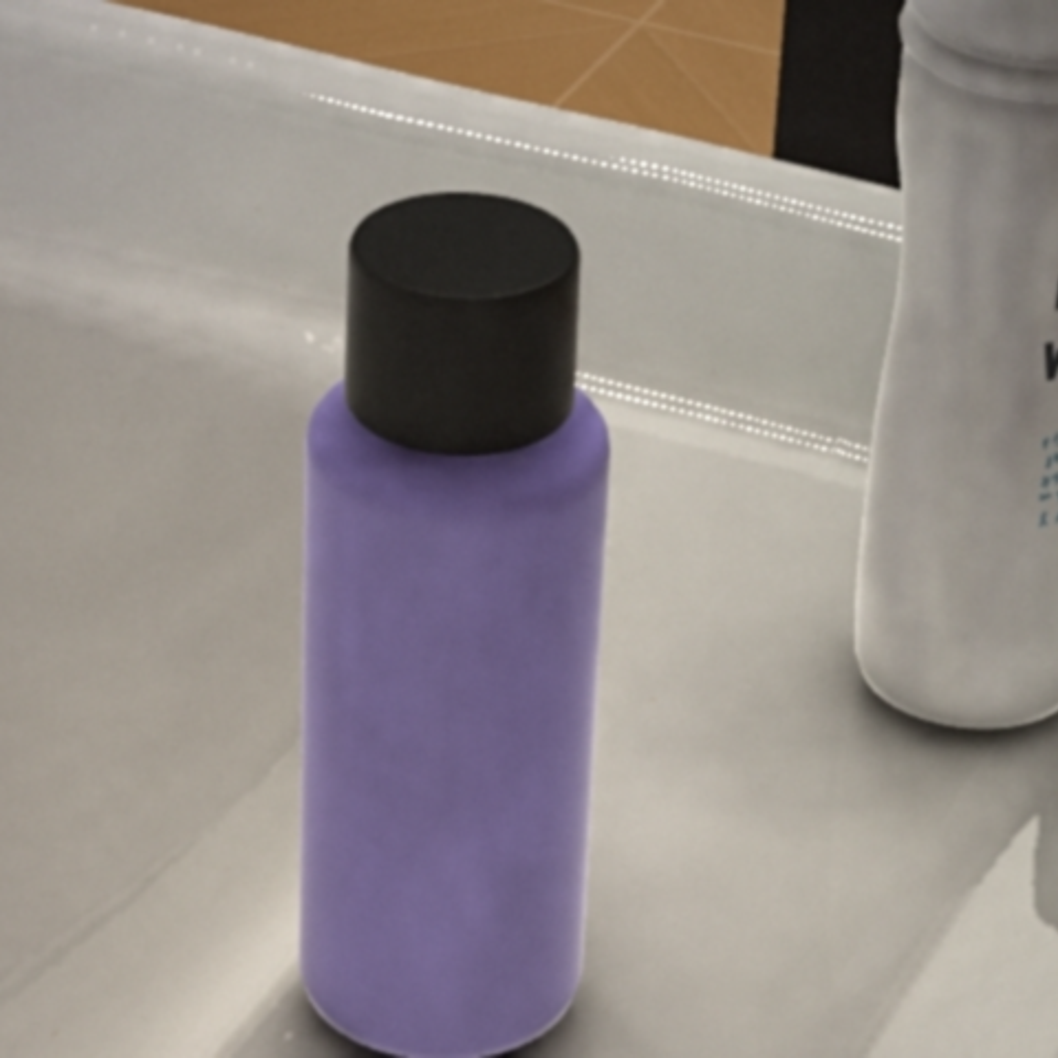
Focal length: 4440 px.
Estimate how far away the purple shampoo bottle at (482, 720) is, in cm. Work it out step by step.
Actual span ≈ 4.0 cm
Edges: (302, 716), (594, 724)
Apparent span = √((594 - 302)² + (724 - 716)²) = 292 px
Depth = focal length · actual span / apparent span = 4440 · 4.0 / 292 = 60.8 cm
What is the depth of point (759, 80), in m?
2.572
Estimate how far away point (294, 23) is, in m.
2.608
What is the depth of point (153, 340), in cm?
80.7
